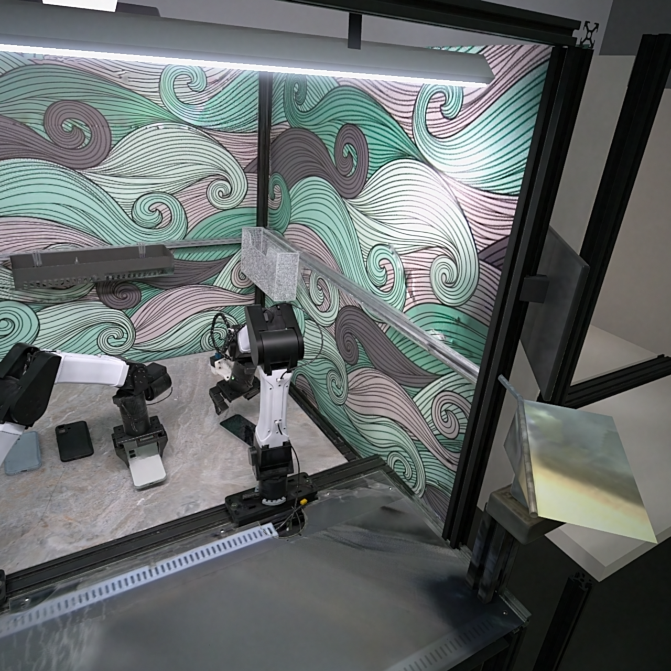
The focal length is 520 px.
camera range gap pixel column 296, row 310 over pixel column 150, row 11: 1.08 m
d_depth(pixel column 131, row 487, pixel column 572, row 28): 0.50 m
camera depth of pixel column 147, row 129: 1.44 m
point-to-point distance pixel column 150, row 11–the black phone case located at column 76, row 441: 1.05 m
camera range to the black phone case located at column 76, row 441: 1.29 m
depth to pixel column 331, row 99: 1.28 m
pixel column 541, row 105 camera range: 0.75 m
estimated 3D distance, pixel column 331, row 99 to pixel column 147, row 129: 0.54 m
